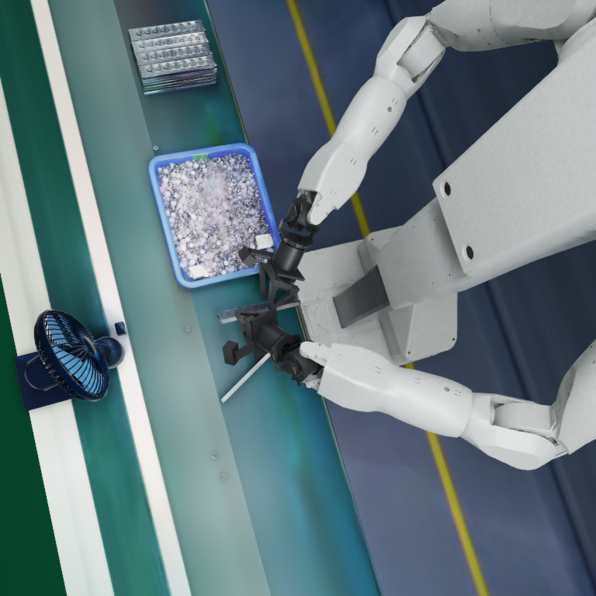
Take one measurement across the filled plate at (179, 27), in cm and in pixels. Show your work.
Physical size ≈ 18.4 cm
Edges: (129, 34), (203, 26)
Size in pixels = √((203 - 129)² + (34 - 26)²) = 74 px
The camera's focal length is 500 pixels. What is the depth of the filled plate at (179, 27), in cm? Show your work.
Depth = focal length × physical size / size in pixels = 500 × 18.4 / 74 = 124.3 cm
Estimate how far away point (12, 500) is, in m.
1.034
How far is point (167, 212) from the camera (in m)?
1.218
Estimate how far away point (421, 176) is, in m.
2.326
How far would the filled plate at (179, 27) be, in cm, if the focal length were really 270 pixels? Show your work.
Depth = focal length × physical size / size in pixels = 270 × 18.4 / 74 = 67.1 cm
